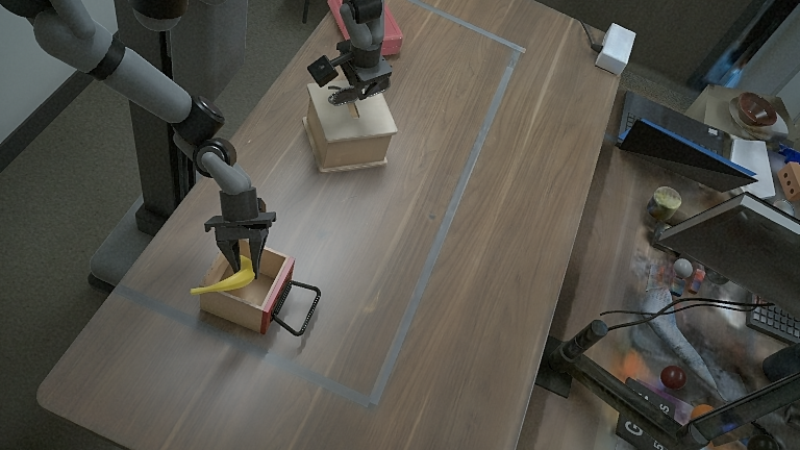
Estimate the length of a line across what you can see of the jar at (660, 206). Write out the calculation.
Actual size ≈ 8.9 cm
Endpoints: (653, 217), (674, 189)
Size in pixels = √((674 − 653)² + (217 − 189)²) = 35 px
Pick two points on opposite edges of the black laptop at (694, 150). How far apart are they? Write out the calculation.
Actual size ≈ 38.0 cm
Endpoints: (619, 118), (753, 175)
Size in pixels = √((753 − 619)² + (175 − 118)²) = 146 px
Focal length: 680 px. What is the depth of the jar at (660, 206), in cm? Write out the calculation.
Depth = focal length × actual size / size in pixels = 680 × 8.9 / 35 = 172.9 cm
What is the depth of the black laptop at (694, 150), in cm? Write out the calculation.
Depth = focal length × actual size / size in pixels = 680 × 38.0 / 146 = 177.0 cm
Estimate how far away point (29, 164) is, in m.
2.246
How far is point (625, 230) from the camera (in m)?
1.678
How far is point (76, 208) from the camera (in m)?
2.196
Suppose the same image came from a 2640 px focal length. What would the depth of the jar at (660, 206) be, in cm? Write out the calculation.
Depth = focal length × actual size / size in pixels = 2640 × 8.9 / 35 = 671.3 cm
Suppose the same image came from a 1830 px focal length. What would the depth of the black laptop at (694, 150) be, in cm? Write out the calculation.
Depth = focal length × actual size / size in pixels = 1830 × 38.0 / 146 = 476.3 cm
